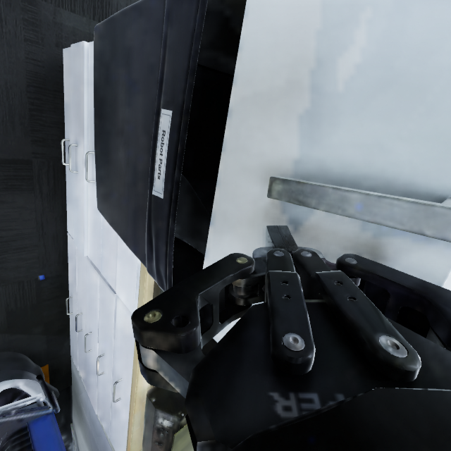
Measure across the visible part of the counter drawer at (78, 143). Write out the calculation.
Real span ≈ 75.8 cm
Edges: (77, 248), (79, 42)
Span in pixels = √((79 − 77)² + (248 − 42)²) = 206 px
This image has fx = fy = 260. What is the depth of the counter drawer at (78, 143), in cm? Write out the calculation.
Distance = focal length × real span ÷ span in pixels = 260 × 75.8 ÷ 206 = 95.7 cm
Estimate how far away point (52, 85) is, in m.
1.106
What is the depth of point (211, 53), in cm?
45.5
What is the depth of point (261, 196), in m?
0.192
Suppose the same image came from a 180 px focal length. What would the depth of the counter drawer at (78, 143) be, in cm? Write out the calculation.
Distance = focal length × real span ÷ span in pixels = 180 × 75.8 ÷ 206 = 66.2 cm
